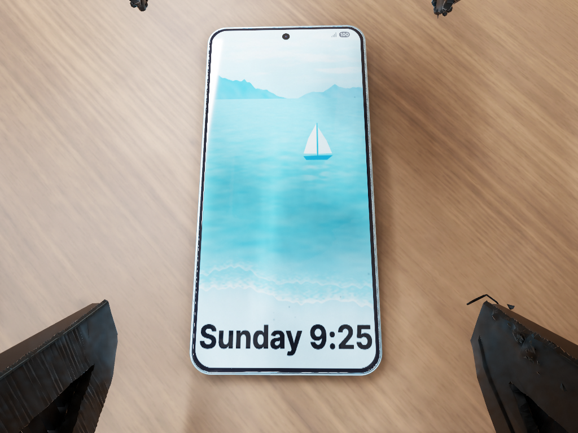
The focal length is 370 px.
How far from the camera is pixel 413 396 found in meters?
0.138

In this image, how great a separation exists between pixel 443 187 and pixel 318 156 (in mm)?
56

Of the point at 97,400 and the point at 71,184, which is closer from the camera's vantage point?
the point at 97,400

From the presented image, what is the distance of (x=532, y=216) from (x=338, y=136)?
0.088 meters

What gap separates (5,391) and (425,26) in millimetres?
201

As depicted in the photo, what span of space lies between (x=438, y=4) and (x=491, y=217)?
3.40 inches

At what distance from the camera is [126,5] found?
0.177 metres

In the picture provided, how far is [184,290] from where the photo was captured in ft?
0.480

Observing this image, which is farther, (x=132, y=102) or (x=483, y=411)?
(x=132, y=102)

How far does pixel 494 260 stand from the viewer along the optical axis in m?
0.150

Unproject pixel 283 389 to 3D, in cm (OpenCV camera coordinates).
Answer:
(-0.2, 6.6, 13.8)

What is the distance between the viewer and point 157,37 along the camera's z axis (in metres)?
0.173

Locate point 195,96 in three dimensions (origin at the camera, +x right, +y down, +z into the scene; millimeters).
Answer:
(-43, -54, 166)

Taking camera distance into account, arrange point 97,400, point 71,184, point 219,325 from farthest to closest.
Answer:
point 71,184 > point 219,325 > point 97,400

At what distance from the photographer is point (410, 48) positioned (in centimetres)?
17.2

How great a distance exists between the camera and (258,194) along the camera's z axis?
0.147m

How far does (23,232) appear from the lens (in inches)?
5.96

